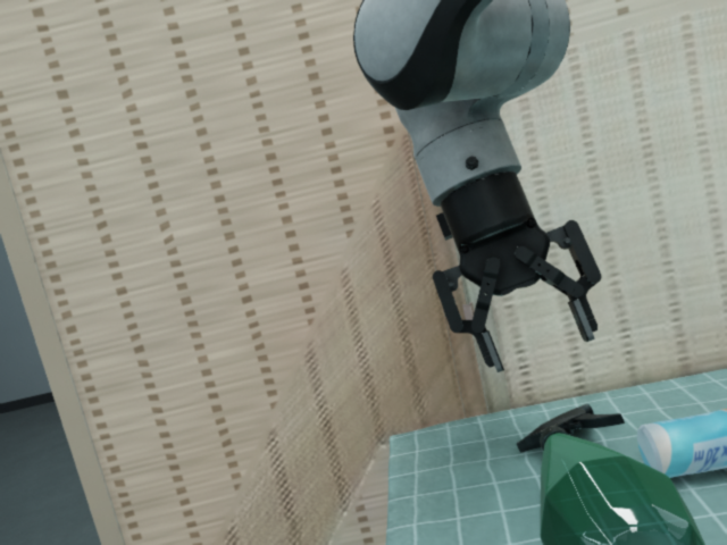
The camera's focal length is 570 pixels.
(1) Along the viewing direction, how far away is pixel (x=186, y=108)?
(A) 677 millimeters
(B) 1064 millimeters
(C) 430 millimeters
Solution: A
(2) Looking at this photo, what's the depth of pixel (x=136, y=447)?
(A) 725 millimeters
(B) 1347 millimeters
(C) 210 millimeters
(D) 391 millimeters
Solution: A
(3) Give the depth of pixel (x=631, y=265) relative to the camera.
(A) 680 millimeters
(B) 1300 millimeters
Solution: A
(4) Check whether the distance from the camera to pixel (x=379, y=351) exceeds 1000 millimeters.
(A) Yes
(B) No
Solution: B
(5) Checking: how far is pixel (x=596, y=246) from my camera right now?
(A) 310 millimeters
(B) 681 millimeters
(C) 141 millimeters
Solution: B
